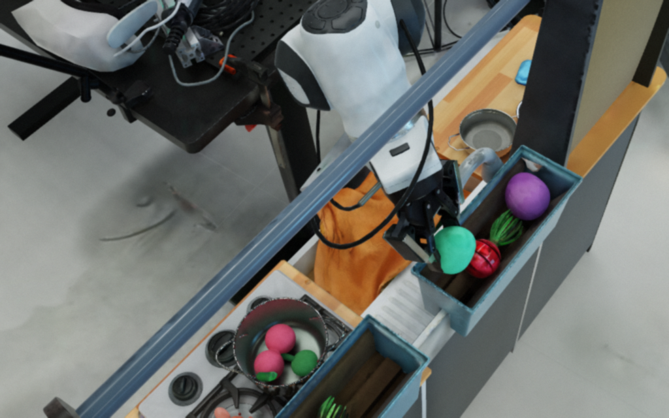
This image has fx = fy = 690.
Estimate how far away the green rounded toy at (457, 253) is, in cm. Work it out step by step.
Physical size ≈ 5.7 cm
Edge pixels: (450, 226), (462, 270)
Size in the image = √((462 − 450)² + (270 − 226)²) = 46 px
Depth = focal length × physical size ÷ size in the image = 690 × 5.7 ÷ 46 = 85.5 cm
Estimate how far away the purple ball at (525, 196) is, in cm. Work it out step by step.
Physical size ≈ 6.4 cm
Edge pixels: (509, 180), (542, 213)
Size in the image = √((542 − 509)² + (213 − 180)²) = 47 px
Depth = focal length × physical size ÷ size in the image = 690 × 6.4 ÷ 47 = 94.0 cm
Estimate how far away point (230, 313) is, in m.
1.078
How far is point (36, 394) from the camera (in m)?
1.663
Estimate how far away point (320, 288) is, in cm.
108.5
